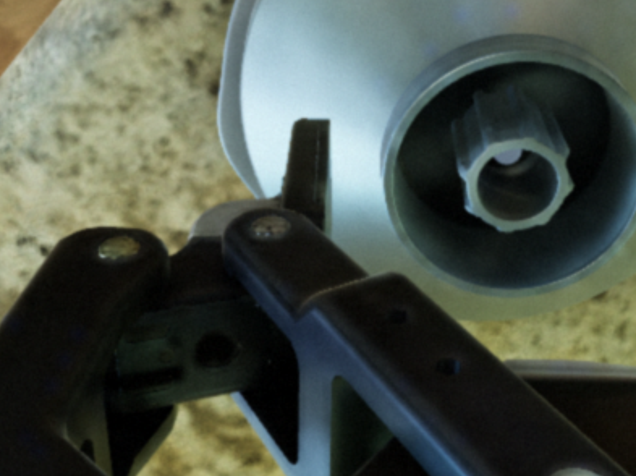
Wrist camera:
**Question:** Find how much the surface at (x=486, y=280) is above or below the end effector axis, per the wrist camera.
[A] 1.4 in down [B] 1.4 in up
**Answer:** [A]

**Question:** Looking down the gripper's axis, how far ahead of the tips is the surface at (x=486, y=280), in inches?
**Answer:** 0.6 in

